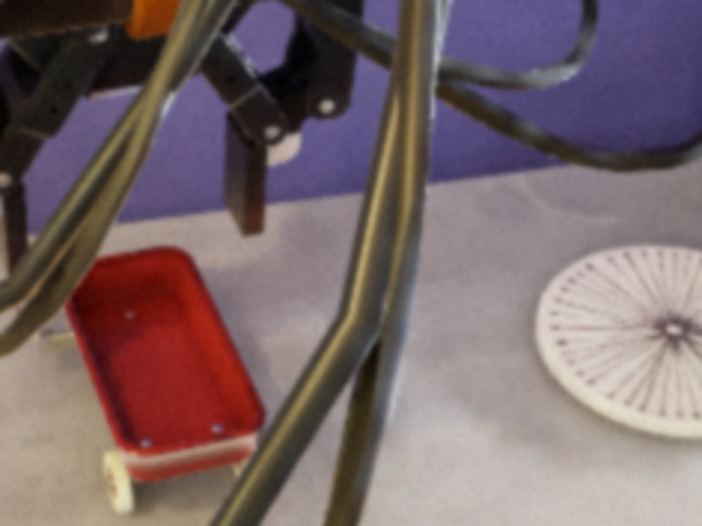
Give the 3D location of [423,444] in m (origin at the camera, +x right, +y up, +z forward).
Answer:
(0.026, -0.064, 0.630)

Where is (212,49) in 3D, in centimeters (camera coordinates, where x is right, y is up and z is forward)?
(-4.0, 6.2, 52.0)

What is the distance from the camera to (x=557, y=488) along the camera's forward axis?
61.7 centimetres

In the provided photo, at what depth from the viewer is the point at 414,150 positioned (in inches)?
9.53

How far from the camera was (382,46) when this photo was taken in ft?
1.348

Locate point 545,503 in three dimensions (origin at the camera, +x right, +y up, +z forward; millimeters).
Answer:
(67, -83, 611)

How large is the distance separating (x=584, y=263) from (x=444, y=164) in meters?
0.107

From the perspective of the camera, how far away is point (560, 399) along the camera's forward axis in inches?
25.67

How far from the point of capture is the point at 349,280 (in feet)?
0.779

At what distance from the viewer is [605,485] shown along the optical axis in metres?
0.619

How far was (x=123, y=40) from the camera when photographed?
515 mm

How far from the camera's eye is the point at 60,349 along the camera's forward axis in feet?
2.084

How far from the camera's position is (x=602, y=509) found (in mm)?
610

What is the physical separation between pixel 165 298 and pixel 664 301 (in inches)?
7.58
